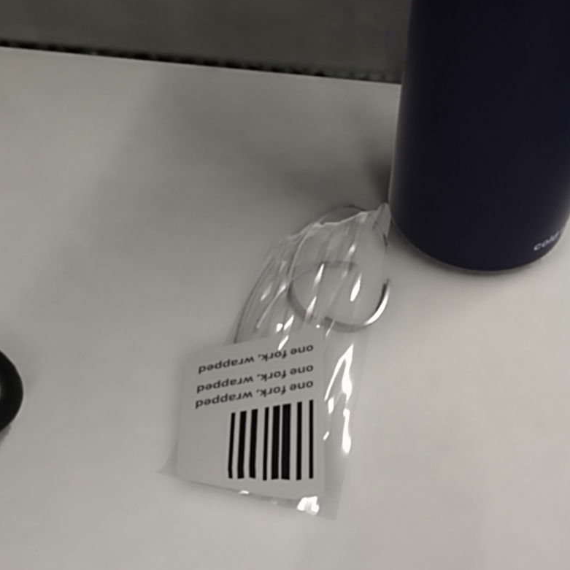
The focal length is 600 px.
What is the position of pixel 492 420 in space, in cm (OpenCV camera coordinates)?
(8.4, 5.5, 23.5)

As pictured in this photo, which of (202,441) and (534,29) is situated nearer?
(534,29)

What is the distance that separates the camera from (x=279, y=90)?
1.292 ft

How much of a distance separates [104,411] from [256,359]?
0.07 metres

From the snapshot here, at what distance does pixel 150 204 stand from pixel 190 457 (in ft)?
0.51

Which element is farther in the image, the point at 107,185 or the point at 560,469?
the point at 107,185

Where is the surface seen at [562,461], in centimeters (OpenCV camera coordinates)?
(10.7, 6.8, 22.2)

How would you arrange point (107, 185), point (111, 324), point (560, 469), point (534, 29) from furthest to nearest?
point (107, 185) > point (111, 324) > point (560, 469) > point (534, 29)

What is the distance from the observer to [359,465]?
0.739 ft

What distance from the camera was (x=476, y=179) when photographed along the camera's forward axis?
0.24m

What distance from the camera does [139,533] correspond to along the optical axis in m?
0.21

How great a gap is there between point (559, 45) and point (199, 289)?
0.18 metres

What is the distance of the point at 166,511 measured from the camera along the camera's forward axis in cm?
21.8

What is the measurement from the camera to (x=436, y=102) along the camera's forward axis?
234 millimetres

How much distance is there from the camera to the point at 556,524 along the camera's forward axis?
0.21 m

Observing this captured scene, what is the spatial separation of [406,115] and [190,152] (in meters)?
0.14

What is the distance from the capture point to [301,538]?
209mm
